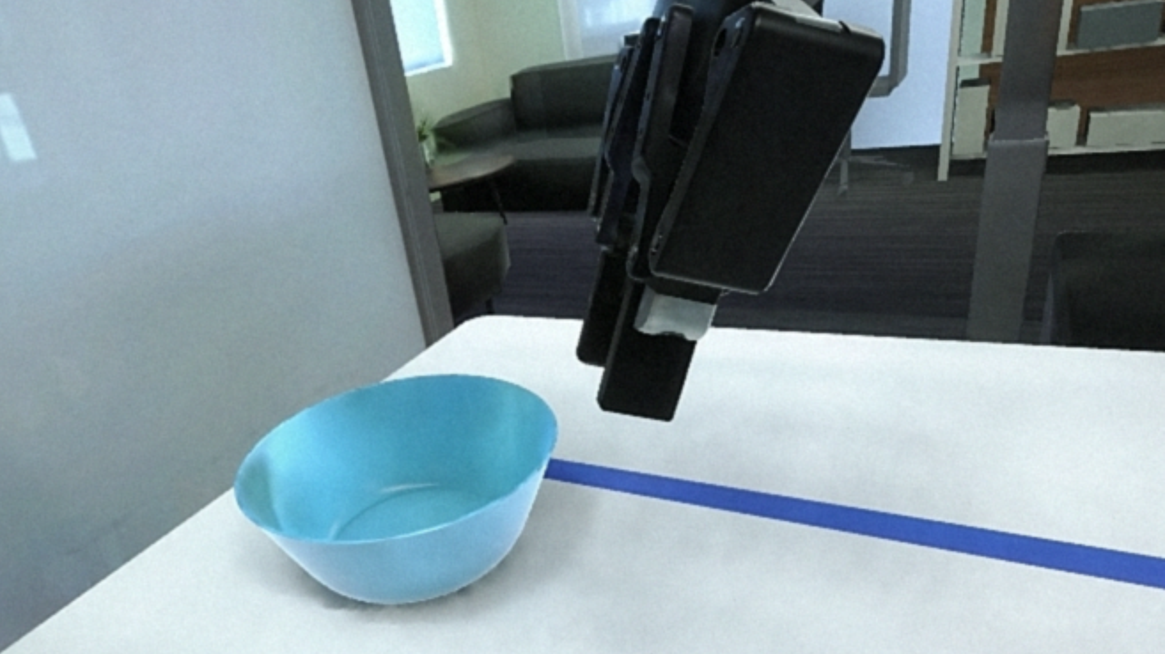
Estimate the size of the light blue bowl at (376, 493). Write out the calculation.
Real span: about 15.5 cm
Opposite edges: (262, 531), (554, 447)
Span in pixels = sqrt((554 - 262)^2 + (531 - 447)^2) = 304 px
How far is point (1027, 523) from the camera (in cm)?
38.9
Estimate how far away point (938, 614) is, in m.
0.346
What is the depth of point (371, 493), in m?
0.502
